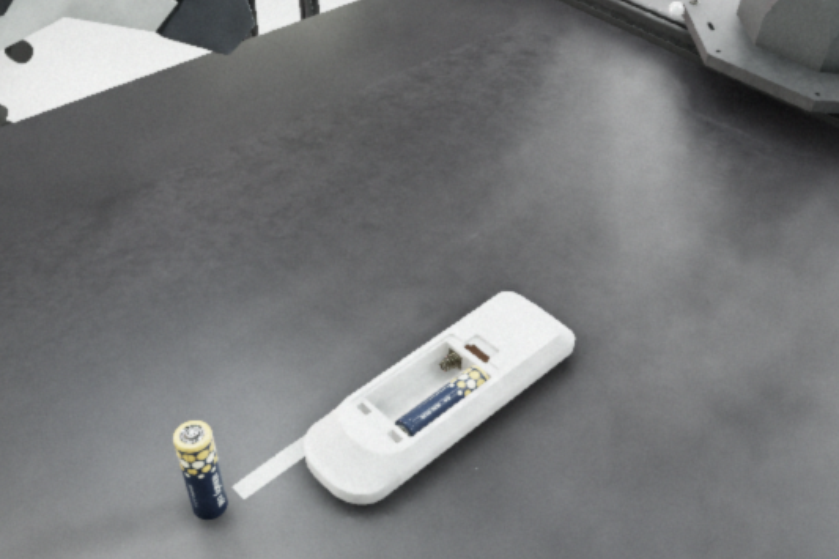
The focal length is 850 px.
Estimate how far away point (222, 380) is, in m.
0.409
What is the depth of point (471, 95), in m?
0.621
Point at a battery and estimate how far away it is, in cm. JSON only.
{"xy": [203, 501], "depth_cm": 34.3}
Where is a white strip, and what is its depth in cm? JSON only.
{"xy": [263, 471], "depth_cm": 37.3}
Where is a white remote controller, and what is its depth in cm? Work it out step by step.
Position in the image: (518, 353)
Edge pixels: (407, 357), (466, 434)
Size in pixels = sqrt((466 - 407)**2 + (434 - 357)**2) = 97 px
Physical size ~ 4.6 cm
Depth = focal length * physical size / size in pixels = 850 * 4.6 / 97 = 40.3 cm
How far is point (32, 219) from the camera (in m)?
0.484
